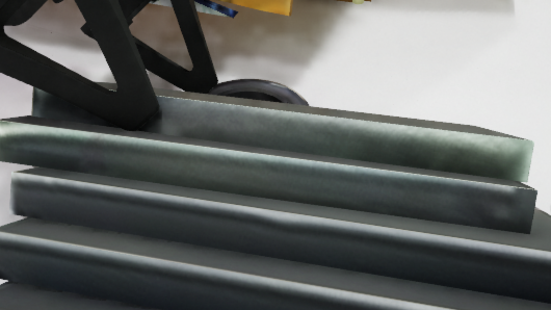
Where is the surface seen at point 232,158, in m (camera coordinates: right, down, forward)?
(-0.014, 0.001, 0.179)

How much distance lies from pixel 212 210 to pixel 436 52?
236 mm

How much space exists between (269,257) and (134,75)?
8.1 centimetres

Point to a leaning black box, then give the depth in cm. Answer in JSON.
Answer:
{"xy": [95, 273], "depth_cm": 15.1}

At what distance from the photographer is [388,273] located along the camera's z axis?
0.156 meters

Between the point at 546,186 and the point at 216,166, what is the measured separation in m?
0.169

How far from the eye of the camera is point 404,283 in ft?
0.500

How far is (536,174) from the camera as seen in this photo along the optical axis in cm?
26.6

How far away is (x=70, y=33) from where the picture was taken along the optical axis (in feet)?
1.215

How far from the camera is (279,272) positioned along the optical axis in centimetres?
14.9

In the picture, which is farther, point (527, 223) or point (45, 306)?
point (527, 223)

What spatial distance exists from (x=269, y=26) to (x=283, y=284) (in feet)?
0.862

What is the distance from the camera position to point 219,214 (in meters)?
0.163

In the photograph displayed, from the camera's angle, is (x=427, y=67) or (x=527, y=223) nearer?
(x=527, y=223)

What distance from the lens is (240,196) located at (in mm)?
177

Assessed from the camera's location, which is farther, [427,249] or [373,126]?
[373,126]

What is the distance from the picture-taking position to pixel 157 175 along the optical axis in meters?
0.182

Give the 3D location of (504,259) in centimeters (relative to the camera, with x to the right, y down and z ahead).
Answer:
(6.3, 2.9, 15.0)
